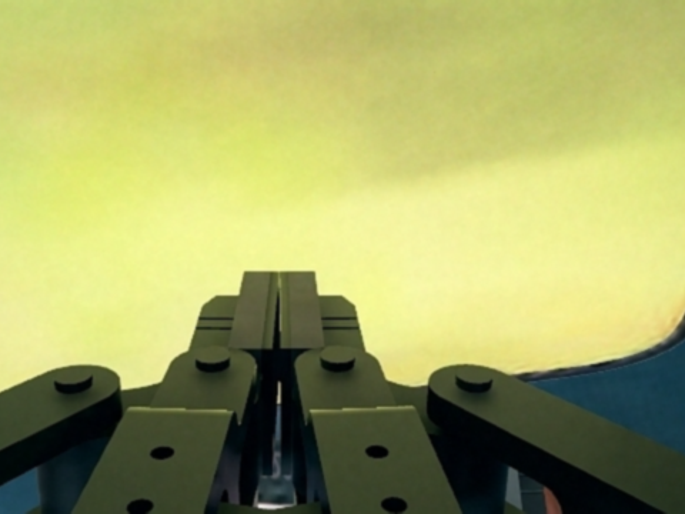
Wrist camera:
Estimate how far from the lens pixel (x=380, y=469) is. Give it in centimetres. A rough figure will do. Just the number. 8
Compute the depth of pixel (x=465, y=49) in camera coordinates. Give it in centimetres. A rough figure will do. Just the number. 18
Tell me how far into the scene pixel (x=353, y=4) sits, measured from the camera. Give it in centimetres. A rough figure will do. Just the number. 17
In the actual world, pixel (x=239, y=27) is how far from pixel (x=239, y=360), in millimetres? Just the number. 82
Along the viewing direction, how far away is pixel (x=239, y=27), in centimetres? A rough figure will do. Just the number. 17
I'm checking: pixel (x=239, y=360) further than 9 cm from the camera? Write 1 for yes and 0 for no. 1
